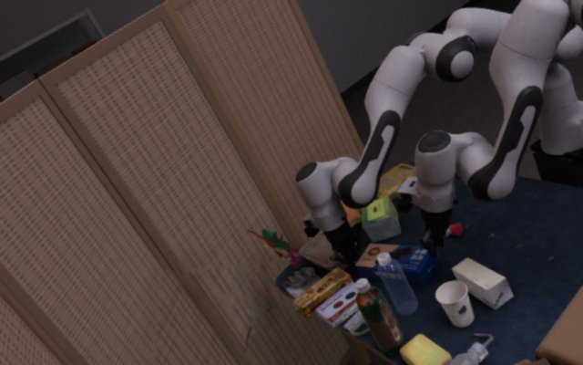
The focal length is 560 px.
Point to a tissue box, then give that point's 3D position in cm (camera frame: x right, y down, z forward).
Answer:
(374, 220), at (25.1, 11.4, 167.6)

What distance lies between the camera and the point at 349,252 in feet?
5.08

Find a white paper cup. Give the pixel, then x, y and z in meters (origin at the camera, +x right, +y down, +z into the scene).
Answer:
(456,309), at (0.370, 0.284, 1.246)

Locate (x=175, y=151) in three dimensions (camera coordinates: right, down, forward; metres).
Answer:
(-0.366, -0.096, 1.754)

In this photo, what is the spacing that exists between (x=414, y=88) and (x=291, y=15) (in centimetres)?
80.1

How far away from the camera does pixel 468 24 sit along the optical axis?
4.569 feet

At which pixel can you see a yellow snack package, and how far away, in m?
[327, 284], 1.558 m

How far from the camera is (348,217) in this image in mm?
1794

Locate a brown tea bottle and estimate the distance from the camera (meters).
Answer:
[393,341], 1.277 meters

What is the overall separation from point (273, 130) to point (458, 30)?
32.34 inches

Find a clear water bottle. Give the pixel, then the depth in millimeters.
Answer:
(392, 278), 1334 millimeters

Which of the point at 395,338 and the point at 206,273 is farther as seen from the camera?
the point at 206,273

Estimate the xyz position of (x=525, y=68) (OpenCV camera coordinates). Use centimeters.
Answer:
(45.4, -22.0, 108.2)

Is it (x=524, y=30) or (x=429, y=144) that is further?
(x=429, y=144)

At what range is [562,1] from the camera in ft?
3.43

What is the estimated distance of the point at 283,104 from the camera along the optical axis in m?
2.06

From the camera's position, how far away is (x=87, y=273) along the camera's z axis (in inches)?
55.05

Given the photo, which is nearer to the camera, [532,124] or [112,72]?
[532,124]

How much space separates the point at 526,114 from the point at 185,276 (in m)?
1.12

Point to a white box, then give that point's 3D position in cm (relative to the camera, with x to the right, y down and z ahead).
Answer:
(496,291), at (46.5, 24.7, 126.1)

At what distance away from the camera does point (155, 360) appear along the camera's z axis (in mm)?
1523

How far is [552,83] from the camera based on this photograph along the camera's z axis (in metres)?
1.55

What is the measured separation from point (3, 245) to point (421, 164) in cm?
92.1
